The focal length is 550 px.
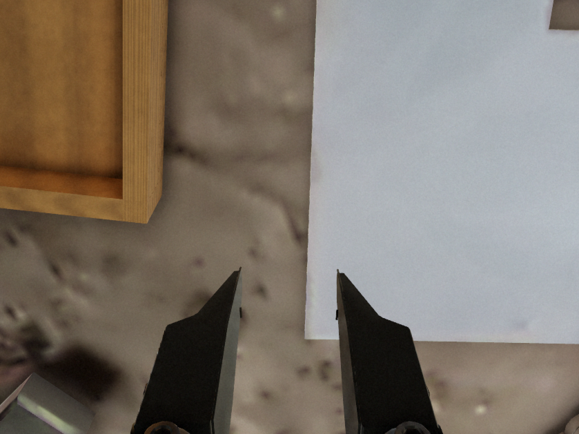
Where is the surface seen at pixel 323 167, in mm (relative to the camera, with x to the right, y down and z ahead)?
(12, -18, 199)

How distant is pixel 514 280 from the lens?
0.218m

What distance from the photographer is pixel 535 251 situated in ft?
0.696

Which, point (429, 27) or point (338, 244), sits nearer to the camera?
point (429, 27)

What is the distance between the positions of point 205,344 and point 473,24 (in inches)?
5.39

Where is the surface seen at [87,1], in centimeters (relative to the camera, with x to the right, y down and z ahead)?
(-6.3, -6.7, 17.0)

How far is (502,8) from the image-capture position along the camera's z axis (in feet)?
0.575

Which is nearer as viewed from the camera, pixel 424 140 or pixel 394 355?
pixel 394 355

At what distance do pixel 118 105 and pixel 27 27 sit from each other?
0.117ft

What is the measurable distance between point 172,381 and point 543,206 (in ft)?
0.530

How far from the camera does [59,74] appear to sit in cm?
17.9

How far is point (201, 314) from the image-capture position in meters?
0.115

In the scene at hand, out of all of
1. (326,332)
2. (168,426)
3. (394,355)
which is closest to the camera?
(168,426)

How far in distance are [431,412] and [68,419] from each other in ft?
0.661

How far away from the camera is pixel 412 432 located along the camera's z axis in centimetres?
8.1

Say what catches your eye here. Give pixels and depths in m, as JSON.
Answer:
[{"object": "wooden tray", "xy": [136, 78], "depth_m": 0.163}]

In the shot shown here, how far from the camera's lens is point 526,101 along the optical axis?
188 mm

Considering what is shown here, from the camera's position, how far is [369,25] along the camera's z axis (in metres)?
0.178
